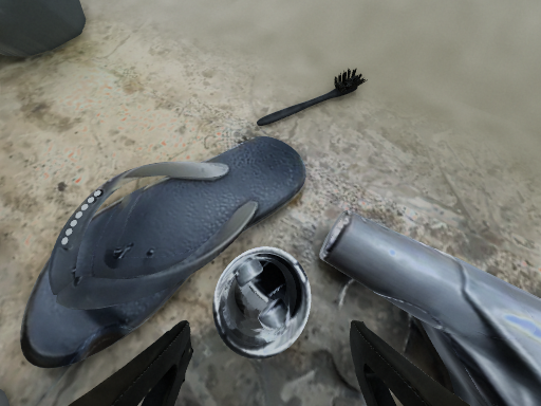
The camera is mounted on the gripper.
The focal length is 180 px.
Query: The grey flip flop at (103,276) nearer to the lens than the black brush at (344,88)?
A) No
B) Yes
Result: B
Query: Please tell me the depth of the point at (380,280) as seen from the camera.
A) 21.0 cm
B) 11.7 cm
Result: B
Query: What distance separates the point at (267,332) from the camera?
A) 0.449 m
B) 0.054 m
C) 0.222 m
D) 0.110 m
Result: D
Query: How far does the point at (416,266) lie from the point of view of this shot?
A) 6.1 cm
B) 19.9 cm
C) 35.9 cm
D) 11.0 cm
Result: D
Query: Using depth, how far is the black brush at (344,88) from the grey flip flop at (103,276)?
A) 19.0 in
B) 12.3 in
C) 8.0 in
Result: B
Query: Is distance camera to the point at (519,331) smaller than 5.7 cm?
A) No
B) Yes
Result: A
